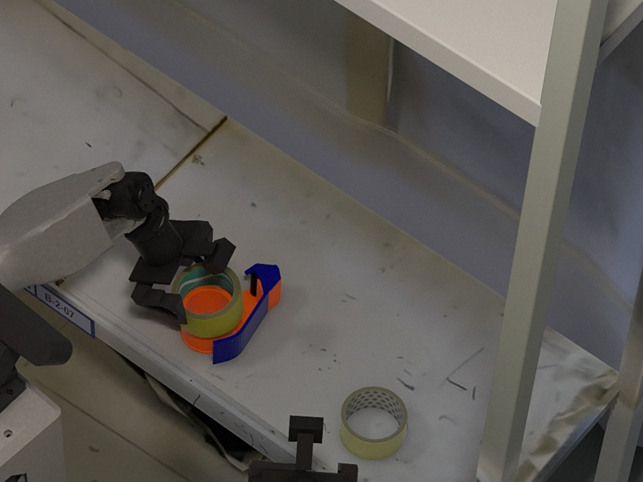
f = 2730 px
Operator: What's the distance from my viewpoint to the metal rack post seen at (524, 352) in feet?
Robot: 10.1
Operator: Please give distance of the metal rack post seen at (524, 352) from the pale yellow tape roll seen at (390, 402). Measure in feet.
Robot: 2.0
Operator: How do the pale yellow tape roll seen at (390, 402) and pixel (52, 347) compare, which is closer to the camera?
Robot: pixel (52, 347)
Operator: For this image, determine the depth of pixel (3, 271). Measure in feet.
Robot: 11.4
